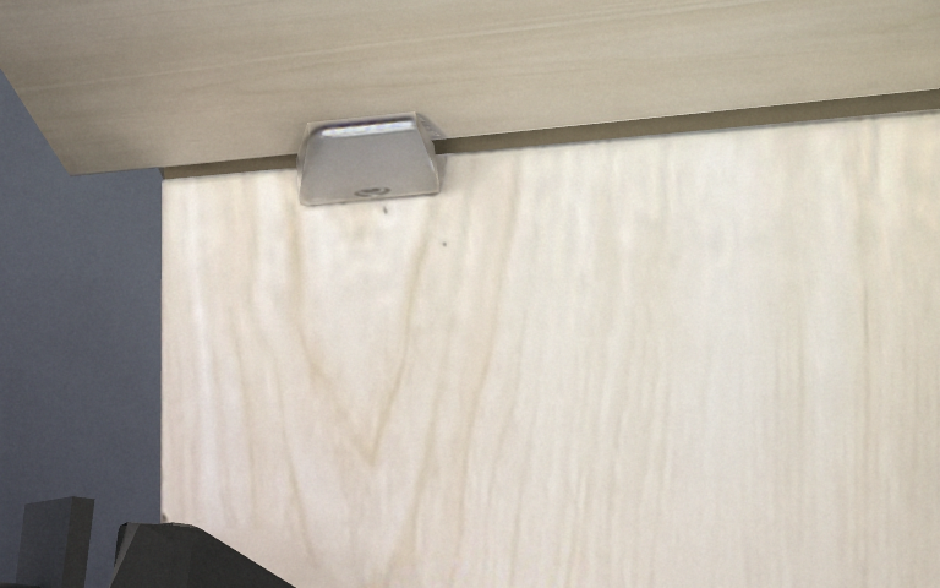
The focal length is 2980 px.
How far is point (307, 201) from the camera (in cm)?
97.6
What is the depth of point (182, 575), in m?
0.761
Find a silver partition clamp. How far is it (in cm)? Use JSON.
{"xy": [327, 165], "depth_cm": 95.0}
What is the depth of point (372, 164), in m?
0.953
